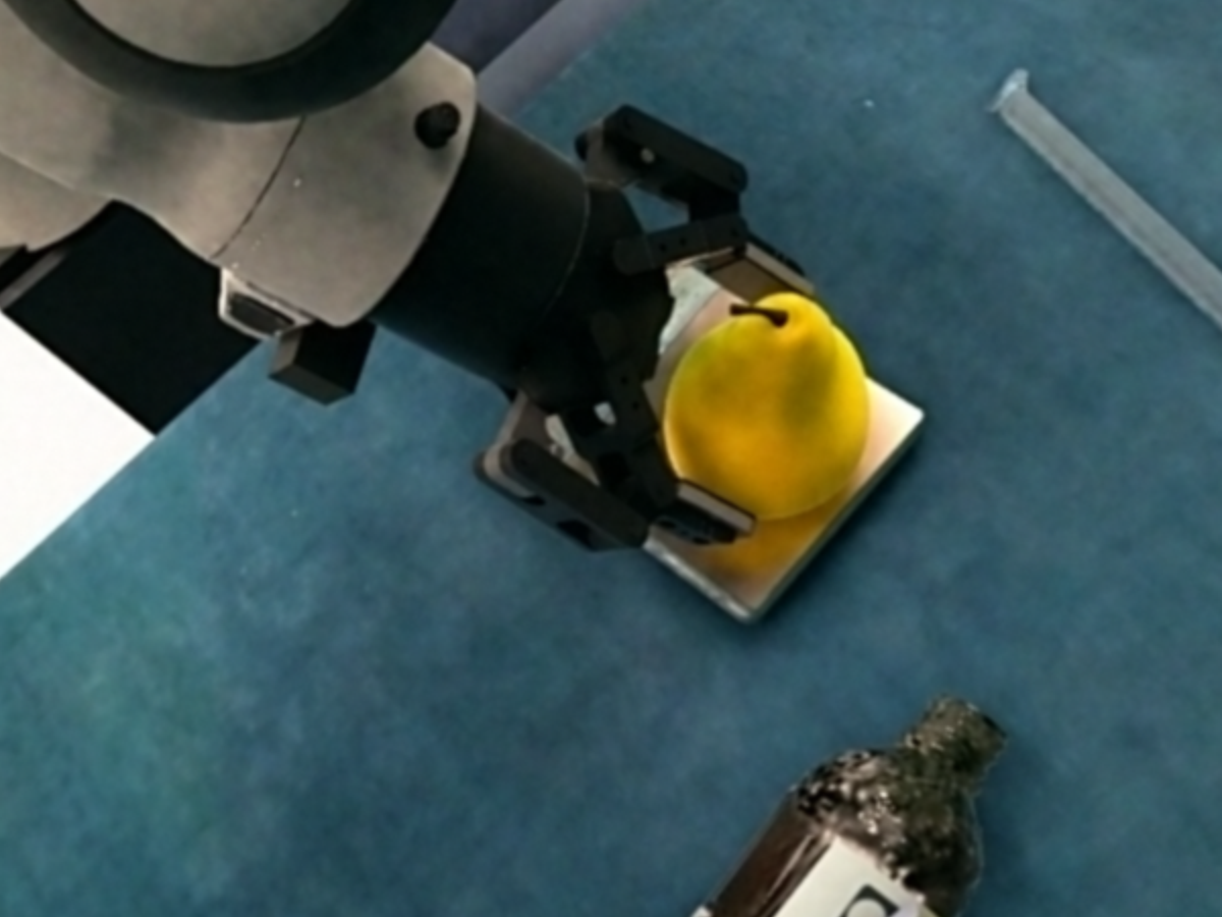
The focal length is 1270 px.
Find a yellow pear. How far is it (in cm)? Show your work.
Location: (781, 428)
Edge pixels: (684, 357), (863, 451)
Span in the image = √((863 − 684)² + (451 − 357)²) = 202 px
Physical span ≈ 7.1 cm
Depth = focal length × physical span ÷ span in the image = 1270 × 7.1 ÷ 202 = 44.6 cm
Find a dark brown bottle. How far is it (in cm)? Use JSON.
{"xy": [785, 907], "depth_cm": 39.4}
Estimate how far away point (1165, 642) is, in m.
0.442
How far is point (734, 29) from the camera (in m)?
0.572
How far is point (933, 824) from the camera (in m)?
0.392
